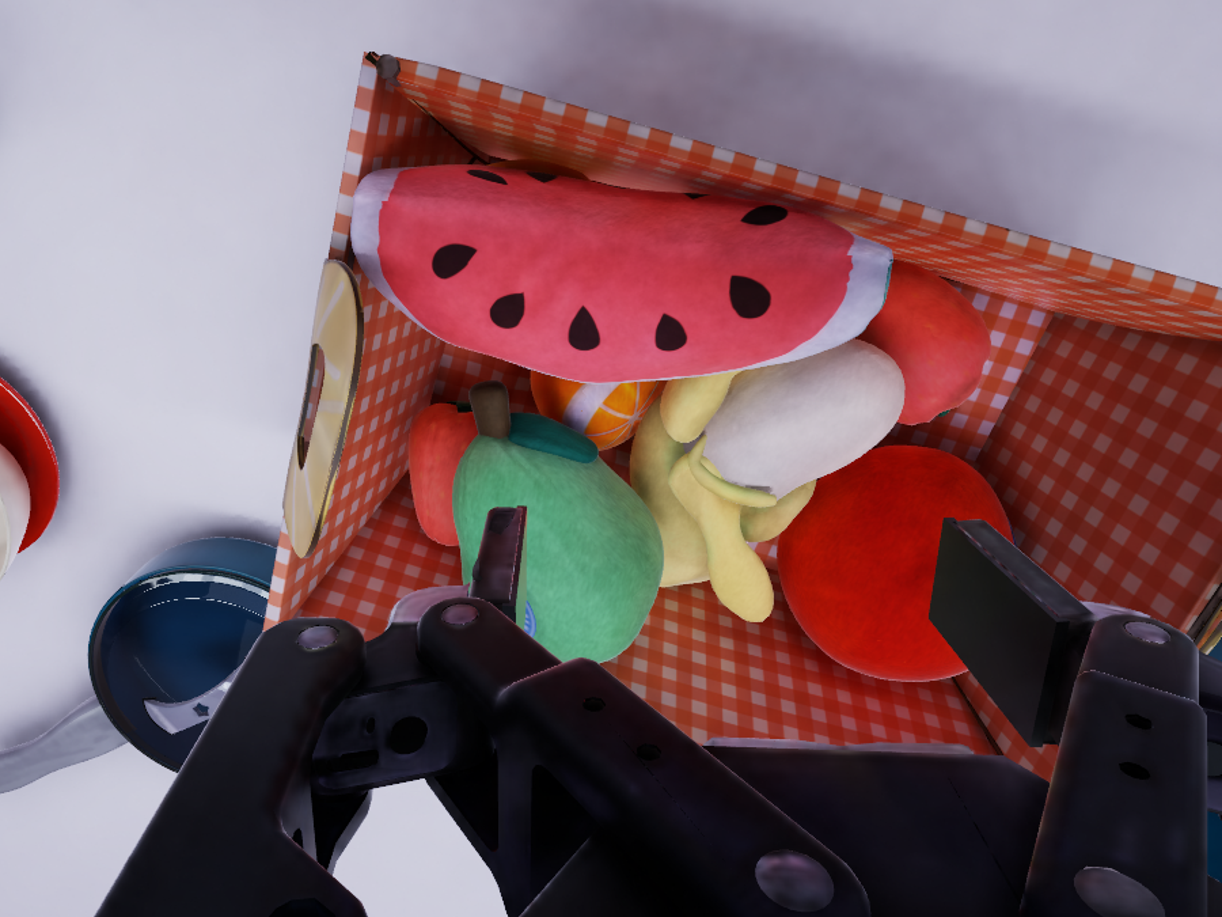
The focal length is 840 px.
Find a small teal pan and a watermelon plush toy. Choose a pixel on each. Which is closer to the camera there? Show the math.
Small teal pan: pixel (68, 738), depth ≈ 37.8 cm
Watermelon plush toy: pixel (625, 288), depth ≈ 21.0 cm
Depths: 21.0 < 37.8
Answer: watermelon plush toy
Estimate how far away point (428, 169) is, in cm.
21.8
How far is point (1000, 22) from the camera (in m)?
0.274
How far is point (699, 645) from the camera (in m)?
0.301
